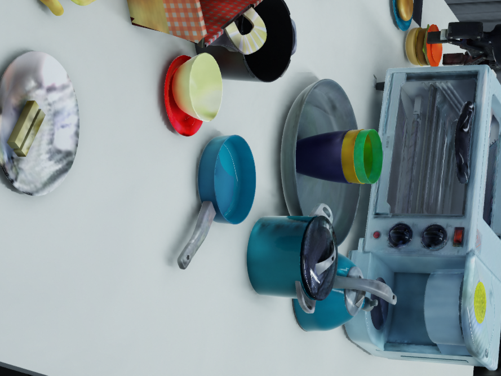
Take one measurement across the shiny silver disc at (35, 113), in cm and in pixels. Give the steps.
Real span ≈ 14.2 cm
Opposite edges: (35, 51), (35, 196)
Apparent span = 196 − 51 = 145 px
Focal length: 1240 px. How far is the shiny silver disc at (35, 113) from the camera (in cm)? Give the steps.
Distance from the camera = focal length × real span ÷ apparent span = 1240 × 14.2 ÷ 145 = 121.4 cm
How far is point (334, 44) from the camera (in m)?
1.941
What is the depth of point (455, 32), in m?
2.145
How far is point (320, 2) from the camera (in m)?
1.896
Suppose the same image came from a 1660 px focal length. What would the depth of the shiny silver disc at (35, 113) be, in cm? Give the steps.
Distance from the camera = focal length × real span ÷ apparent span = 1660 × 14.2 ÷ 145 = 162.6 cm
